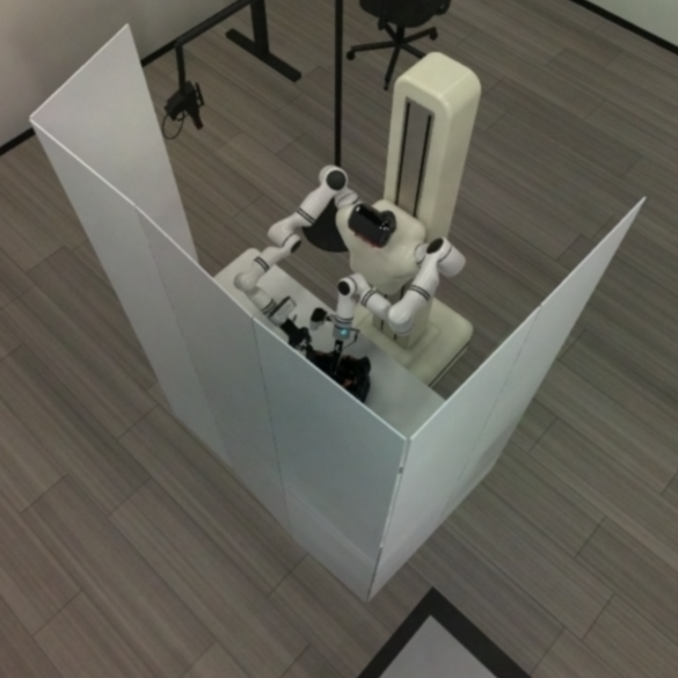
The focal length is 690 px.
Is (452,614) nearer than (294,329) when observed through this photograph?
No

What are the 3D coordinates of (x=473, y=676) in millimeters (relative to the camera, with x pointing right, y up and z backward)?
(398, -997, -2055)

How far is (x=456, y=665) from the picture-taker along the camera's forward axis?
2068mm

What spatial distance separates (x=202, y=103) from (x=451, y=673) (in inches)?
79.83

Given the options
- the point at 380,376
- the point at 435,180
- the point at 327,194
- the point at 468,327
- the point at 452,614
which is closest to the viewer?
the point at 435,180

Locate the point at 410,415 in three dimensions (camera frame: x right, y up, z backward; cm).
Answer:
(25.6, -27.2, -246.1)

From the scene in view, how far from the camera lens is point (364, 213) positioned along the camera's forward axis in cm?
213.5

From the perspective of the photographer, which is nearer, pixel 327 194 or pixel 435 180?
pixel 435 180

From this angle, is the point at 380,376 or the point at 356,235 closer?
the point at 356,235

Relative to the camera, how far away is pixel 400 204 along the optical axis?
7.567ft

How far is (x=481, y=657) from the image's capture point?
2.752 meters

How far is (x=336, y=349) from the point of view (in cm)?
222.8

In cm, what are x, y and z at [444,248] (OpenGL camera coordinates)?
(32.0, 27.4, -208.9)

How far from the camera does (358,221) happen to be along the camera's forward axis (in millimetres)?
2149

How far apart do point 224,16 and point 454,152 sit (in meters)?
0.893

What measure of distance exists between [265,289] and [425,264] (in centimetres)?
83.0

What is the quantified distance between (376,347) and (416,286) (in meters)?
0.560

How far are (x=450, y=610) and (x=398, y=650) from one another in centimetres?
26.7

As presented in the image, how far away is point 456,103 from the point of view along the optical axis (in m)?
1.872

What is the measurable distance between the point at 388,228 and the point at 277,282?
0.744m

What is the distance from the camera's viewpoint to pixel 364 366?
240.8 cm

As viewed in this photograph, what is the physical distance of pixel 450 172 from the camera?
6.965 ft

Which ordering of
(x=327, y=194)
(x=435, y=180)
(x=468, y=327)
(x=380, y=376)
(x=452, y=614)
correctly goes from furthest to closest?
(x=468, y=327), (x=452, y=614), (x=380, y=376), (x=327, y=194), (x=435, y=180)
